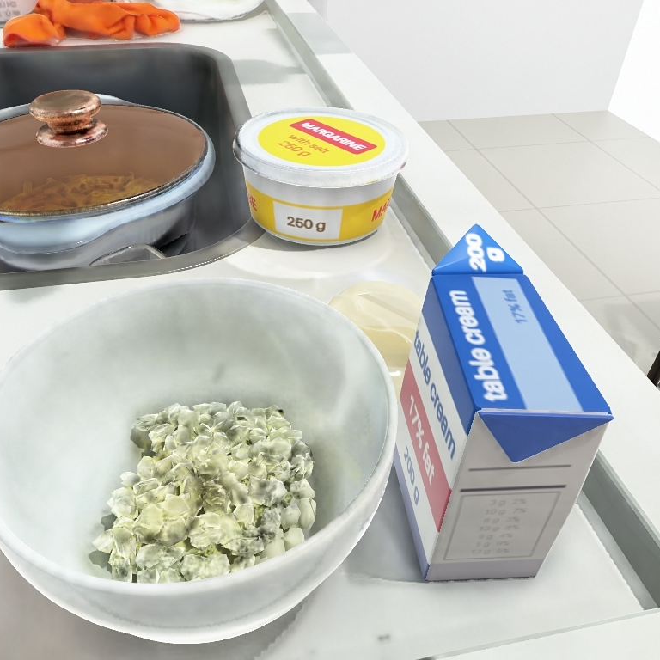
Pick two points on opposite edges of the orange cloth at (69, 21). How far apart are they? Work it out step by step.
Actual span ≈ 20.7 cm
Endpoints: (5, 24), (178, 18)
Apparent span = √((178 - 5)² + (24 - 18)²) = 173 px
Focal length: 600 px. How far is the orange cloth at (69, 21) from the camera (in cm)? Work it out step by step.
Distance = focal length · actual span / apparent span = 600 · 20.7 / 173 = 71.8 cm
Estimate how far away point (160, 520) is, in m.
0.193
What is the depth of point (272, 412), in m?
0.236
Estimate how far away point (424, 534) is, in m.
0.207
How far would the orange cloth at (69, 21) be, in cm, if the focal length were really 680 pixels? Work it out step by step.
Distance = focal length · actual span / apparent span = 680 · 20.7 / 173 = 81.4 cm
